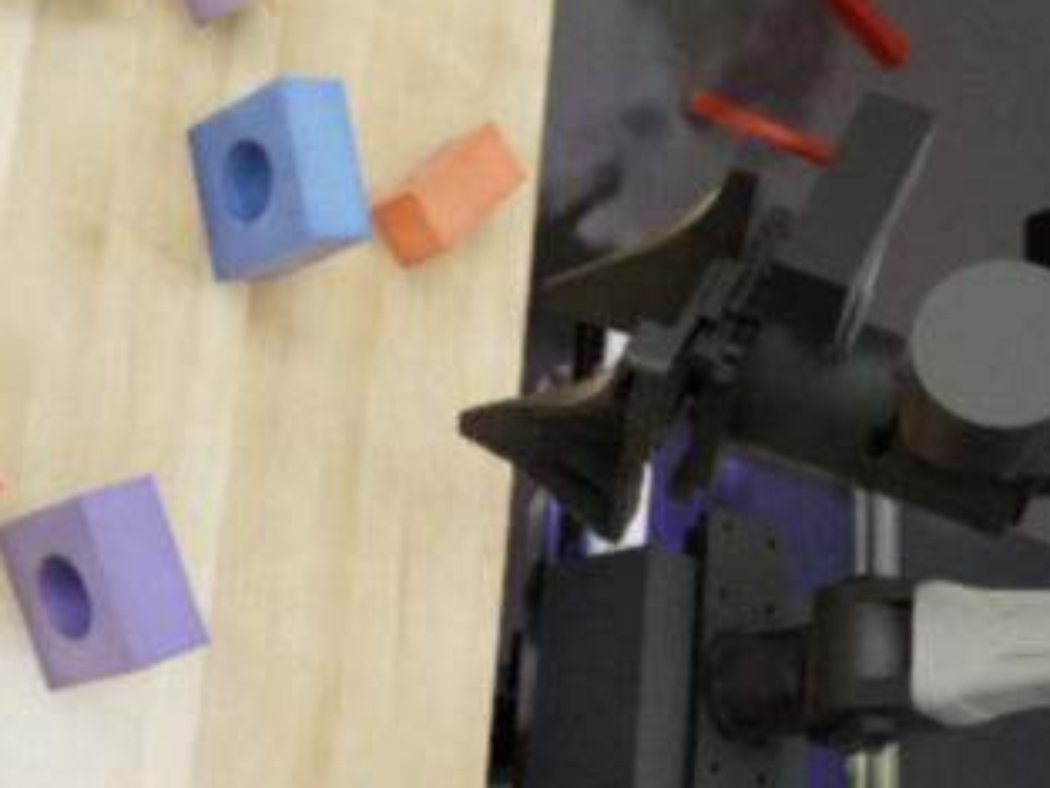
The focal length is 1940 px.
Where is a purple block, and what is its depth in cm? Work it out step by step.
Pixel: (115, 541)
Edges: (70, 497), (131, 673)
Span in pixels = √((131 - 70)² + (673 - 497)²) = 186 px
True span ≈ 7.5 cm
Distance from the camera = focal length · true span / span in pixels = 1940 · 7.5 / 186 = 78.2 cm
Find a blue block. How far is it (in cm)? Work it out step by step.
Pixel: (293, 202)
Edges: (260, 87), (295, 271)
Span in pixels = √((295 - 260)² + (271 - 87)²) = 187 px
True span ≈ 8.5 cm
Distance from the camera = focal length · true span / span in pixels = 1940 · 8.5 / 187 = 88.2 cm
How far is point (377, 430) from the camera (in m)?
0.969
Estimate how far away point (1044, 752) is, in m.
1.527
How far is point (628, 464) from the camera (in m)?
0.690
